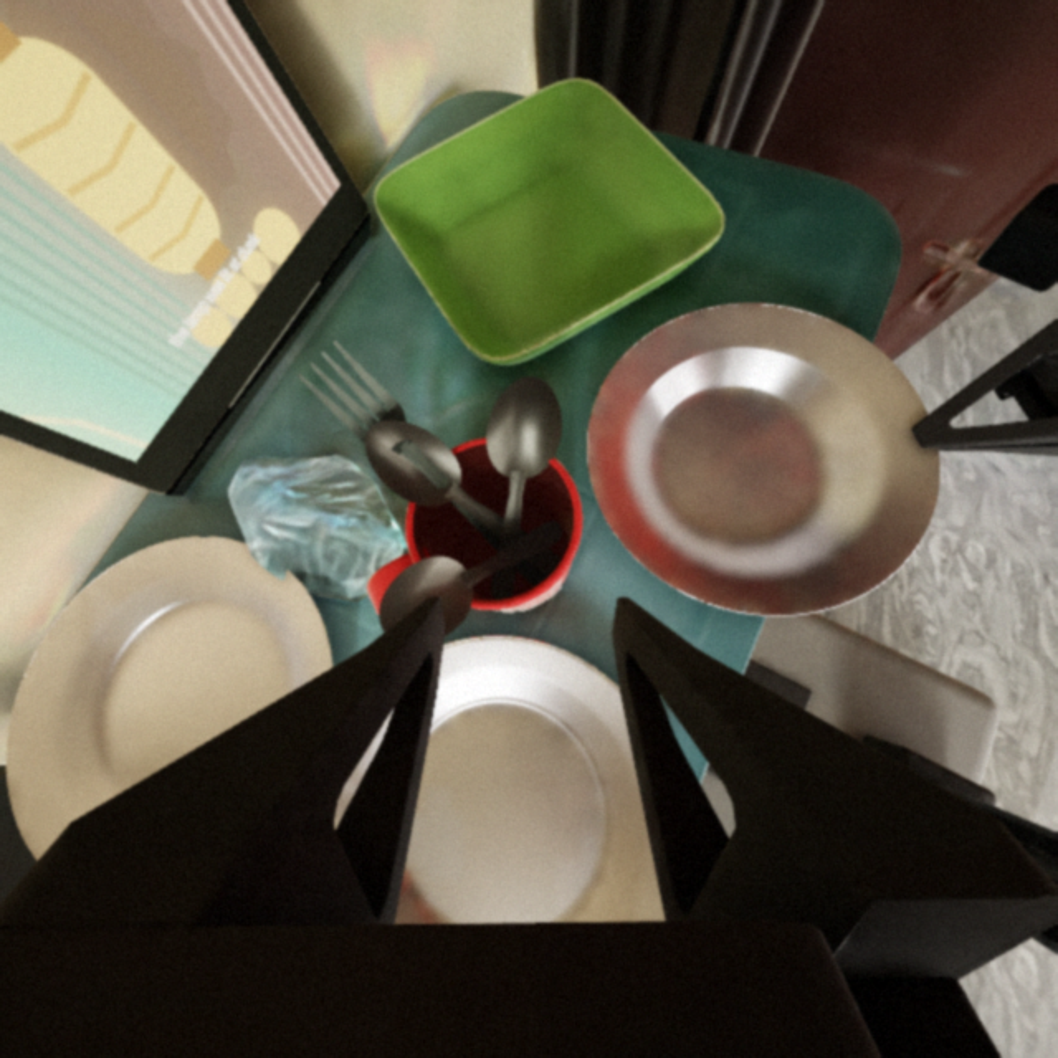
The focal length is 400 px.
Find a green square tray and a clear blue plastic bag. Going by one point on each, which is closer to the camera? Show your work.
Green square tray: pixel (495, 225), depth ≈ 34.8 cm
Clear blue plastic bag: pixel (298, 533), depth ≈ 27.0 cm
Depths: 27.0 < 34.8
Closer: clear blue plastic bag
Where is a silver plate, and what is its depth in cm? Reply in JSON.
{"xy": [734, 506], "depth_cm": 27.5}
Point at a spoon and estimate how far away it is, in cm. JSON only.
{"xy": [509, 447], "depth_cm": 19.8}
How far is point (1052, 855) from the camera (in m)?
0.385
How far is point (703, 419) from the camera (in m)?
0.290
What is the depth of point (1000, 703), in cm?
81.6
